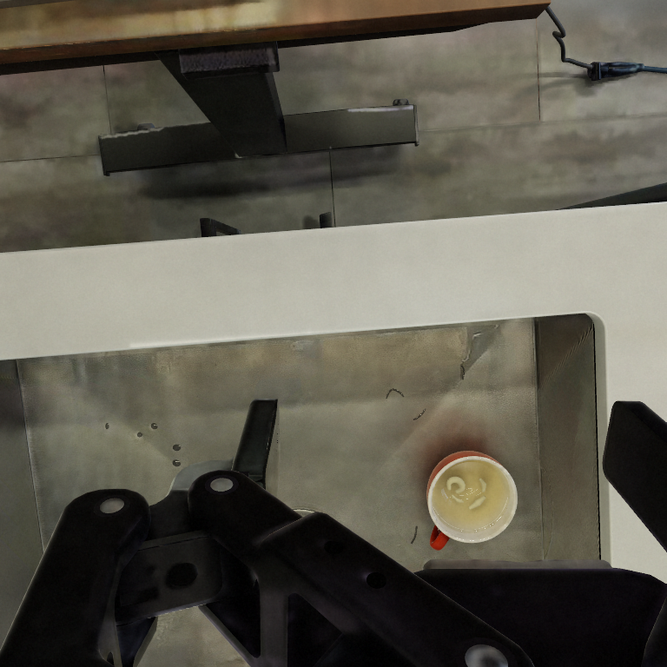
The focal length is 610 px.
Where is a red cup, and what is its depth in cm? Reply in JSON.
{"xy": [489, 505], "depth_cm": 64.3}
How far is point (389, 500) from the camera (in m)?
0.698
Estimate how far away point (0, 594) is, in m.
0.591
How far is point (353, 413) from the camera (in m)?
0.682
